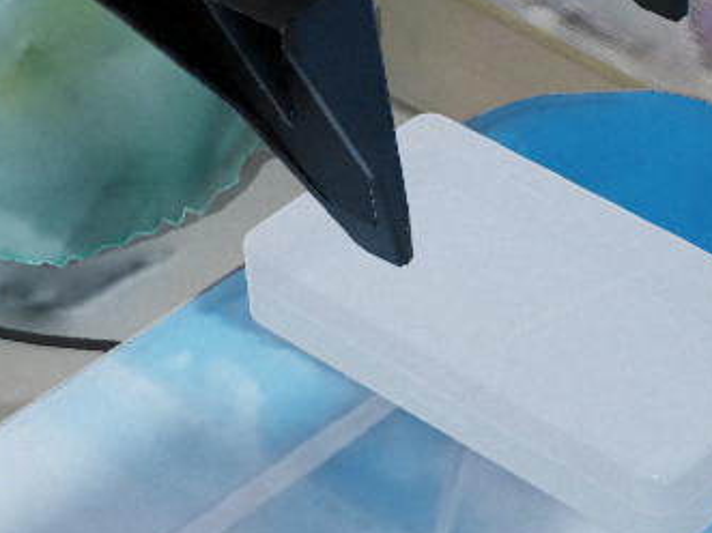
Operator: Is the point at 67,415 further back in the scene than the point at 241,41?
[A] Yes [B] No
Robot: [A]
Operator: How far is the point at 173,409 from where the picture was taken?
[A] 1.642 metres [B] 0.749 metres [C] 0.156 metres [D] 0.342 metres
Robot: [B]
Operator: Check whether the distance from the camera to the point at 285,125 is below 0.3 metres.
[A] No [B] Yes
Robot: [A]
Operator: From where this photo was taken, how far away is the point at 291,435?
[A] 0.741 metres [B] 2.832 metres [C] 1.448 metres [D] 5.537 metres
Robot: [A]
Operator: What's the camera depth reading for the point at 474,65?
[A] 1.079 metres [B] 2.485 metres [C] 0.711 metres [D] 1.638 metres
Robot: [D]
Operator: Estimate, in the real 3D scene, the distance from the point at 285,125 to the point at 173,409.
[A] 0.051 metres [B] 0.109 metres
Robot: [B]
